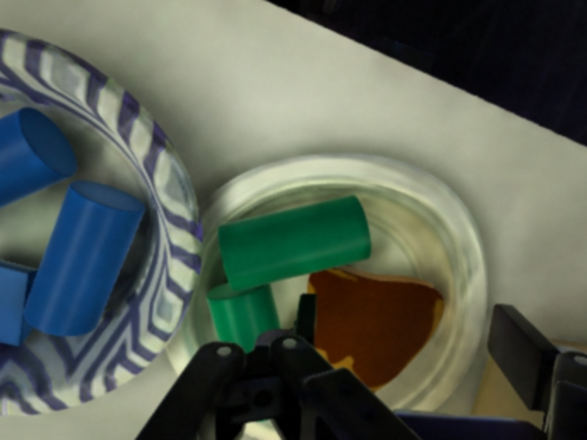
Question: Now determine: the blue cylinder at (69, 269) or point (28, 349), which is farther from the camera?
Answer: Looks like point (28, 349).

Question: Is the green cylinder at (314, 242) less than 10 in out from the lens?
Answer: yes

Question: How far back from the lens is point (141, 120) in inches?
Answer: 5.5 in or so.

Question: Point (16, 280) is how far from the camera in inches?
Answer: 6.5 in or so.

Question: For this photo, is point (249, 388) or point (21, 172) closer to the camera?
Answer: Point (249, 388).

